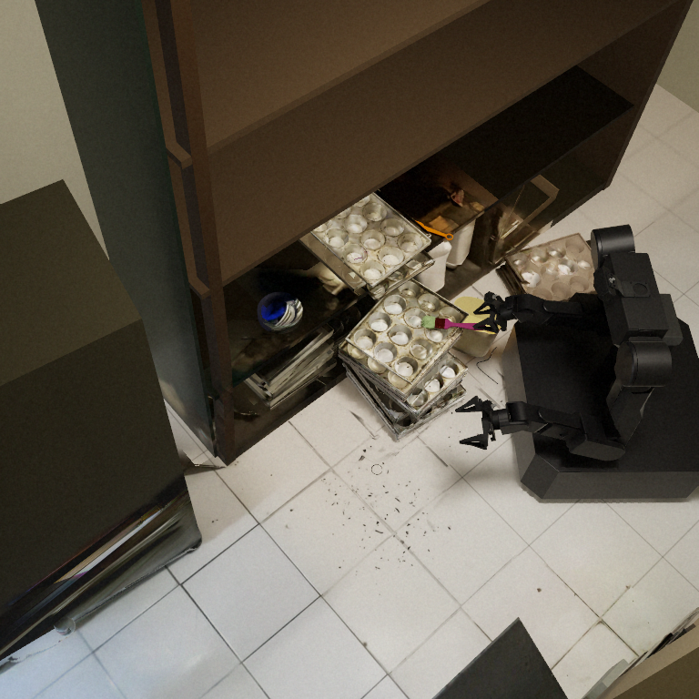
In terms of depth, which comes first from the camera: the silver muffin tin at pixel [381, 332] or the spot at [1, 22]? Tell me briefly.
the spot at [1, 22]
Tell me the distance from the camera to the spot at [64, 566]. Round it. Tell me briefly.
About 7 feet.
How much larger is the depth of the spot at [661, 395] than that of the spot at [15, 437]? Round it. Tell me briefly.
4 feet more distance.
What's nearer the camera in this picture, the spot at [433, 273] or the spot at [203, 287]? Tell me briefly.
Pretty sure it's the spot at [203, 287].
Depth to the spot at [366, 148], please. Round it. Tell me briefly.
About 7 feet.
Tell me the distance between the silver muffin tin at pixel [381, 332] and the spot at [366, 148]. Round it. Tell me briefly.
approx 2 feet
